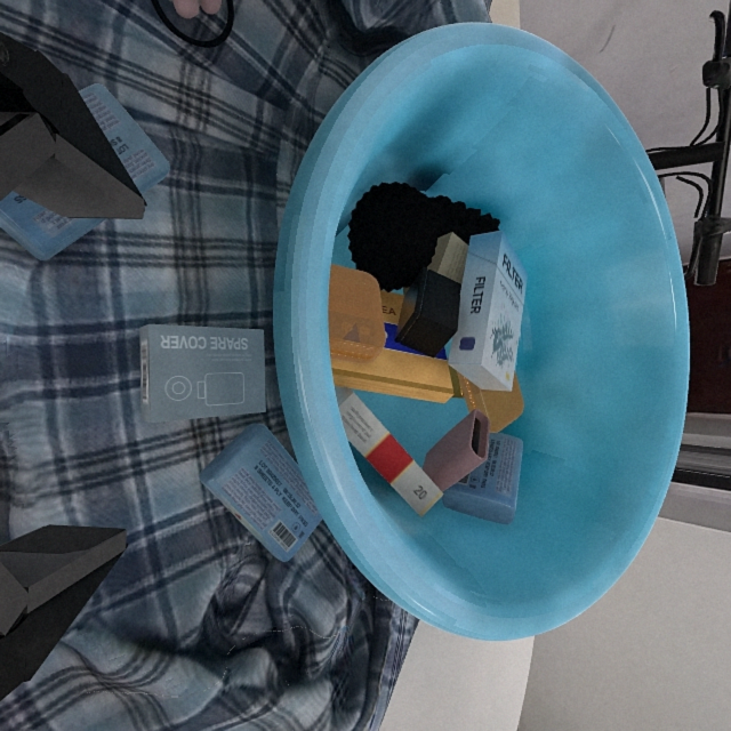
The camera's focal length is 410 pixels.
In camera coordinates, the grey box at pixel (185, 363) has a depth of 0.207 m.
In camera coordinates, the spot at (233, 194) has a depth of 0.244 m.
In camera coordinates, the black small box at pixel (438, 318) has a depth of 0.236 m.
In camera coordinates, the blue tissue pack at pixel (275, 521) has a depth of 0.238 m.
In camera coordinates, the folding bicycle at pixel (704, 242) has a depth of 0.820 m.
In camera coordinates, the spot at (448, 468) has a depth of 0.262 m.
